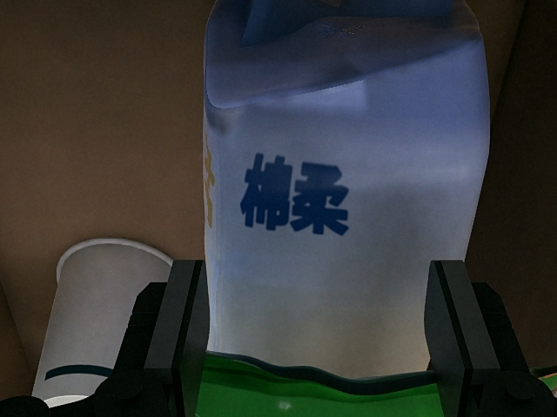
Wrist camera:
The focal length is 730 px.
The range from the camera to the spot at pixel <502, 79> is 298 mm.
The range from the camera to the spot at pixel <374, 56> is 215 mm.
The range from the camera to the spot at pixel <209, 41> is 241 mm.
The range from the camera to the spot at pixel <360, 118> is 209 mm.
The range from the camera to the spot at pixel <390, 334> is 247 mm.
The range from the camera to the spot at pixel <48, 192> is 348 mm.
